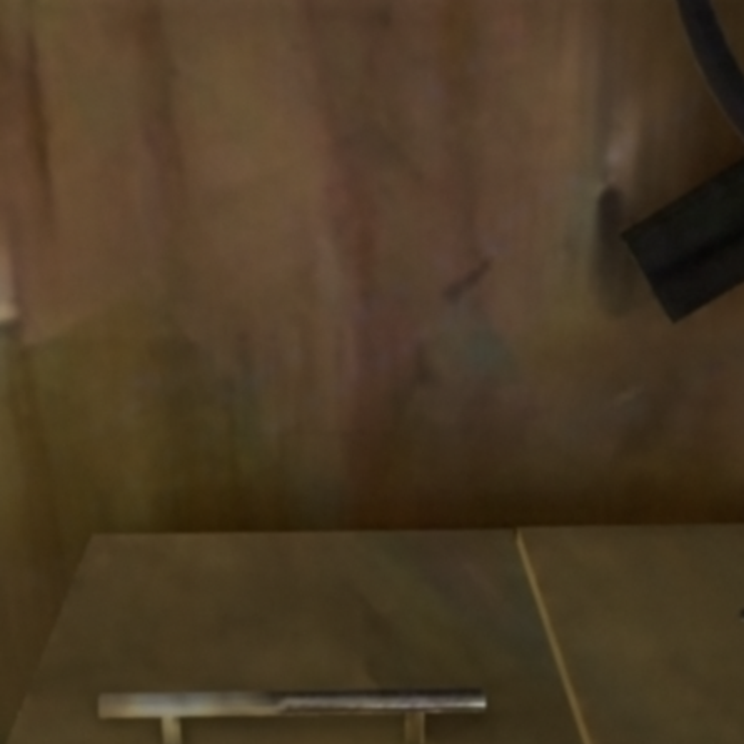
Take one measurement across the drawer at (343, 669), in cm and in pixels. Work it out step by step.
True span ≈ 29.9 cm
Opposite edges: (35, 675), (557, 665)
Span in pixels = sqrt((557 - 35)^2 + (675 - 665)^2) = 522 px
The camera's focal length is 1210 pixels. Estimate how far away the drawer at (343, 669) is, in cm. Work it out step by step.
Depth = focal length * true span / span in pixels = 1210 * 29.9 / 522 = 69.3 cm
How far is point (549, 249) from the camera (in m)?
0.871
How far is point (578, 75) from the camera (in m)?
0.825
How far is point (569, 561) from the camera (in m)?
0.815
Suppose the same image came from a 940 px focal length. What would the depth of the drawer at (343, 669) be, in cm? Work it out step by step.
Depth = focal length * true span / span in pixels = 940 * 29.9 / 522 = 53.8 cm
